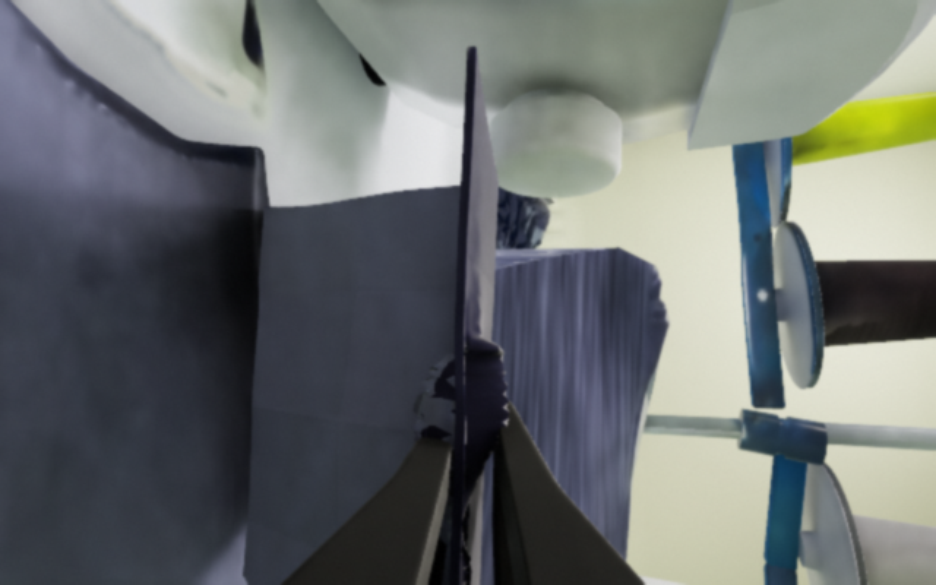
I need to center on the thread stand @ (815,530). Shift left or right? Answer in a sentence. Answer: To bring the tool in line with the thread stand @ (815,530), nudge it right.
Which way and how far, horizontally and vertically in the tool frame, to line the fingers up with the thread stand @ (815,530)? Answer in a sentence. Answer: The sideways and vertical offset from the gripper's axis to the thread stand @ (815,530) is 9.9 in to the right and 10.2 in down.
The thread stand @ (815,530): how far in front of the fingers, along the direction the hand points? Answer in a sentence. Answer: Ignoring sideways offset, the thread stand @ (815,530) is ahead of the fingertips along the tool axis by 6.1 in.
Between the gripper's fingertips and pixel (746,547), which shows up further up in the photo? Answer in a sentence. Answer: The gripper's fingertips are further up in the photo.
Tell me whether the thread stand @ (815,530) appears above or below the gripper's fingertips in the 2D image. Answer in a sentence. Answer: The thread stand @ (815,530) appears below the gripper's fingertips in the 2D image.
